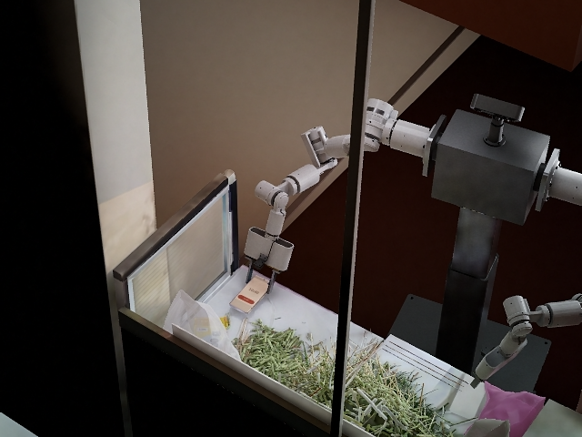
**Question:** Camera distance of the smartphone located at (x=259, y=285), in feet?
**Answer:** 14.7 ft

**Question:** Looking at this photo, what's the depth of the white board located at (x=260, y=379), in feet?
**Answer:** 12.6 ft

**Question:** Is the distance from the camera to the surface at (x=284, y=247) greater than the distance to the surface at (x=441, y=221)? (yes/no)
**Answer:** no

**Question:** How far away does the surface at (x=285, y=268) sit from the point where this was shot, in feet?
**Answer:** 14.5 ft

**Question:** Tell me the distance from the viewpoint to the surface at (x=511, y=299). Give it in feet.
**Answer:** 12.6 ft

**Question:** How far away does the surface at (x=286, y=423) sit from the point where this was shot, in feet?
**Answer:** 12.6 ft

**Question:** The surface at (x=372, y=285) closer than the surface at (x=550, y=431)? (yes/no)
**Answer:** no

